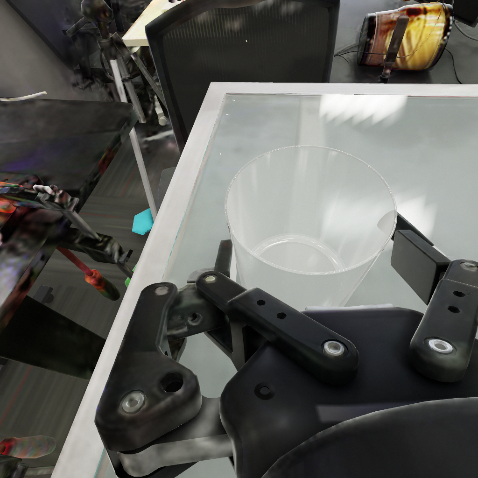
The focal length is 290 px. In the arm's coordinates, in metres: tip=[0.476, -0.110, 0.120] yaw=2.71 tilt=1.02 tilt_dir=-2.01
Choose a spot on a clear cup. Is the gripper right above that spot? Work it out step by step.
Clear cup: pixel (290, 211)
Going straight down, the gripper lands at: (300, 277)
Gap right in the picture: about -0.004 m
Gap up in the picture: about 0.038 m
Picture right, in the arm's axes = (cos(yaw), sin(yaw)) = (cos(2.71), sin(2.71)) = (-0.908, 0.418)
Picture up, in the arm's axes = (-sin(yaw), cos(yaw)) = (-0.418, -0.908)
Move = gap right * picture right + gap up * picture up = -0.004 * (-0.908, 0.418) + 0.038 * (-0.418, -0.908) = (-0.012, -0.036) m
Target = tip + move = (0.476, -0.110) + (-0.012, -0.036) = (0.464, -0.146) m
Distance to move = sqrt((-0.012)^2 + (-0.036)^2) = 0.038 m
Lined up (within 0.02 m)? 0.038 >= 0.02, so no
